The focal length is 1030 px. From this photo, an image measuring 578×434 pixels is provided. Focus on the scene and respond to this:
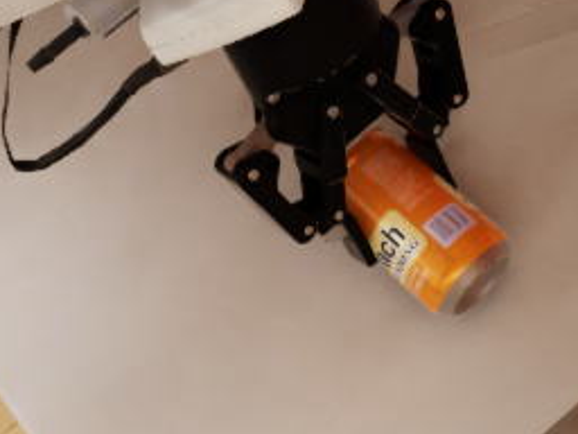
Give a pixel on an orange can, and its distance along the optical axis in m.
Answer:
[430,213], 0.533 m

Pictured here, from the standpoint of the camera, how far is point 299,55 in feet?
1.528

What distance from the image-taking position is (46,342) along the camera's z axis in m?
0.595

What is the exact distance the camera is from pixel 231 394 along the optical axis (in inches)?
22.28

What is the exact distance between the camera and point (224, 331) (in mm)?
583

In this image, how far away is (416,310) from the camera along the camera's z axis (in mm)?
574

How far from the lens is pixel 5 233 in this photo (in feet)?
2.070

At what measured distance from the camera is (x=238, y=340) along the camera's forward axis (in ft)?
1.902

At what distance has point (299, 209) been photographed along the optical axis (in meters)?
0.531
